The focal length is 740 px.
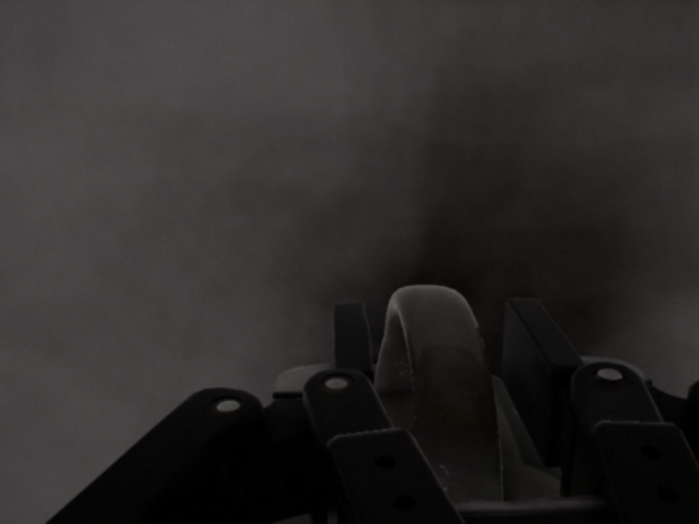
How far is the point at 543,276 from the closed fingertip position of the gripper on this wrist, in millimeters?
53

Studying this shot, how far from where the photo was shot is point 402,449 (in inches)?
3.98

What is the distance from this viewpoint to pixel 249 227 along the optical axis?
0.203 metres

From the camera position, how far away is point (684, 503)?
3.52 inches

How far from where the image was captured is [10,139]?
192 millimetres

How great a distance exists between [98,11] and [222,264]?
72mm

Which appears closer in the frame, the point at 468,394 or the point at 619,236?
the point at 468,394

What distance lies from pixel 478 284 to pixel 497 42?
0.218 ft

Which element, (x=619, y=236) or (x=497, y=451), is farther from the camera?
(x=619, y=236)

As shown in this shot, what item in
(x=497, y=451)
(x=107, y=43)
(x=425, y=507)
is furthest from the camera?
(x=107, y=43)

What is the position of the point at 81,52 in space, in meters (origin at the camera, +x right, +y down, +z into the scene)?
(-0.068, -0.053, 0.186)

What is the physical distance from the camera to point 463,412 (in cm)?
14.3

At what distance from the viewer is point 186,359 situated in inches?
8.47

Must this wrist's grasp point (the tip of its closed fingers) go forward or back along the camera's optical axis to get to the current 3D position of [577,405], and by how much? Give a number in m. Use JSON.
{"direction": "back", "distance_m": 0.051}

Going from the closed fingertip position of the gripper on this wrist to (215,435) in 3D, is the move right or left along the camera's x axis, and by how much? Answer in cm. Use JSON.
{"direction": "left", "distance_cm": 4.0}

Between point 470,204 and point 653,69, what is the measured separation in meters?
0.059

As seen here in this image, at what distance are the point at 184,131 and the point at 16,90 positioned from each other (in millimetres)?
43

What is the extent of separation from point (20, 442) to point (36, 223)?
0.070m

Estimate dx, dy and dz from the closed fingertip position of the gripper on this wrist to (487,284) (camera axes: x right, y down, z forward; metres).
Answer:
(0.020, -0.012, 0.036)

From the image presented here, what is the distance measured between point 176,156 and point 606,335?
0.439ft

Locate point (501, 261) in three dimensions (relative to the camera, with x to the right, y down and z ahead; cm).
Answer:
(4.3, 0.0, 20.9)

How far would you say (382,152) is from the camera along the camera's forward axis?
197 mm

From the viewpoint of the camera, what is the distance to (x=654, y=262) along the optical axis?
0.211 meters

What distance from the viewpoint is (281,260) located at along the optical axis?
0.206m

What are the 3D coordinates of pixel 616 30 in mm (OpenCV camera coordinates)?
(69, -60, 189)

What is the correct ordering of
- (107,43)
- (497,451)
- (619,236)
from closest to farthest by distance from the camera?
(497,451), (107,43), (619,236)

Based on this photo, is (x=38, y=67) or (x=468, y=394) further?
(x=38, y=67)
